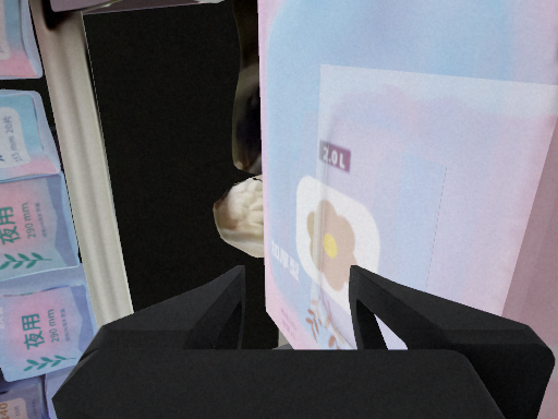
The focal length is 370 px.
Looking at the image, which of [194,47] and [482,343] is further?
[194,47]

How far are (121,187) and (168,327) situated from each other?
33.48 inches

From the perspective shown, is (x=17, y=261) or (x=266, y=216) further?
(x=17, y=261)

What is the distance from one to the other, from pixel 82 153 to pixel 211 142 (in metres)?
0.481

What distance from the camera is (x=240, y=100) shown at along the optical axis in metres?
0.669

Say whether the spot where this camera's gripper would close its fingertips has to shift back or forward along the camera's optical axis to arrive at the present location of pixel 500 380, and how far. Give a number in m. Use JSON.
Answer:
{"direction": "back", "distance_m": 0.077}

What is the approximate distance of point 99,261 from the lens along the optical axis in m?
0.484

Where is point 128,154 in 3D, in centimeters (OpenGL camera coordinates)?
(-33.9, 12.4, -83.5)

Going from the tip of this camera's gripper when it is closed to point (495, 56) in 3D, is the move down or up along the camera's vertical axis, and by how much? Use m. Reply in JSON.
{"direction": "up", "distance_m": 0.079}

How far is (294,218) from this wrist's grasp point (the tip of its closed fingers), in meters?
0.135

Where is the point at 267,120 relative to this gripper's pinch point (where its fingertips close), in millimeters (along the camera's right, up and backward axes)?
(-16, 98, -146)

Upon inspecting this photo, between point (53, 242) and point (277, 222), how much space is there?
323 mm

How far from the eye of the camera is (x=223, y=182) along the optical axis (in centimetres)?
95.5

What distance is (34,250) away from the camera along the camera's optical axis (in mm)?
460

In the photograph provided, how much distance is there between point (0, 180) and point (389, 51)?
1.507 ft

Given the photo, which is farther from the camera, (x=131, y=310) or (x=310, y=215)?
(x=131, y=310)

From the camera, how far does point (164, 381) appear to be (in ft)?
0.202

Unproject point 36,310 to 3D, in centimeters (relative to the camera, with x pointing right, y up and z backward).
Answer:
(-31.8, -13.2, -48.8)

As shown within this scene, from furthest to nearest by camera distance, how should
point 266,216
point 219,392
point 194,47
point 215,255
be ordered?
1. point 215,255
2. point 194,47
3. point 266,216
4. point 219,392

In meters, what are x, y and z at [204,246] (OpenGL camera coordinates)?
(-0.197, -0.096, -0.980)

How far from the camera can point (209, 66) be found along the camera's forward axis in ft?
2.821

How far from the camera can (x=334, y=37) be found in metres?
0.198

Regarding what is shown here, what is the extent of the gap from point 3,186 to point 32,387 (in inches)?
11.61

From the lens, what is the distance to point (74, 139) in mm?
440

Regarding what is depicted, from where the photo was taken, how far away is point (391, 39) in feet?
0.532

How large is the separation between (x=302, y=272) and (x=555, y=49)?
209mm

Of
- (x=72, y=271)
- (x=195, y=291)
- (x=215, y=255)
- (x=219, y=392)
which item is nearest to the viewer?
(x=219, y=392)
